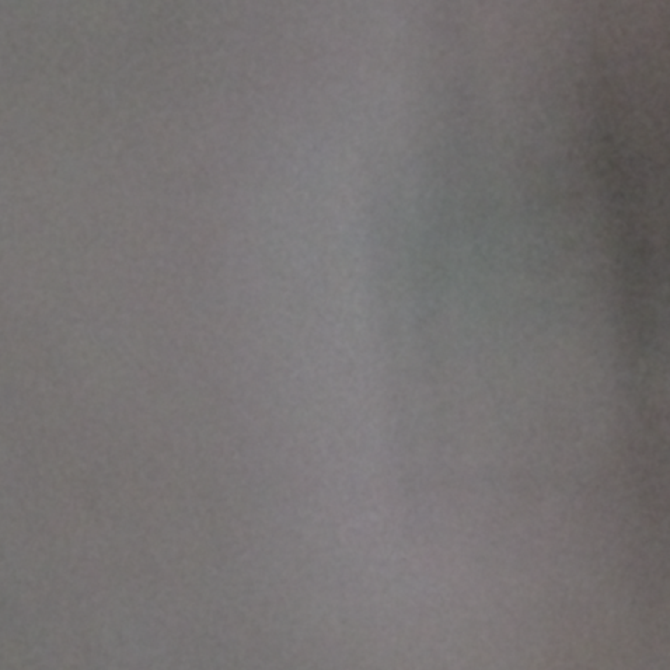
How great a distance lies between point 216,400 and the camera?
10.70 inches

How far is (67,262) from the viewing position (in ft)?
0.919

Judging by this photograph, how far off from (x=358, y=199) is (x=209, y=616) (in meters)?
0.191

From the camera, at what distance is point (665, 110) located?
0.726ft

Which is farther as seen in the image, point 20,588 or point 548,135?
point 20,588

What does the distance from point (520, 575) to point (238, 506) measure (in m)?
0.116

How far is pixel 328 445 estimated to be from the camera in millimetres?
264

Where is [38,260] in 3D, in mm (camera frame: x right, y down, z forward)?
(-132, -30, 283)

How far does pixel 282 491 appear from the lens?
10.66 inches

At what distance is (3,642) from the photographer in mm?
319

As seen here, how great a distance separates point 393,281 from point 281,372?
5.6cm

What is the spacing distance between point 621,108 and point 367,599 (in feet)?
0.717

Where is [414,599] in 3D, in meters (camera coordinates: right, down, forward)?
(0.029, 0.109, 0.265)

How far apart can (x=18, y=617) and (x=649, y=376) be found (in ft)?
1.058

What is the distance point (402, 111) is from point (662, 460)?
0.166 m

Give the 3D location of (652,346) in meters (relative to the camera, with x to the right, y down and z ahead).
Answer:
(0.117, 0.006, 0.233)

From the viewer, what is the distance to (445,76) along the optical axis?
0.238 meters

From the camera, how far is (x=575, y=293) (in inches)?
9.34

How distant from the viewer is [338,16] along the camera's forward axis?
0.799 ft
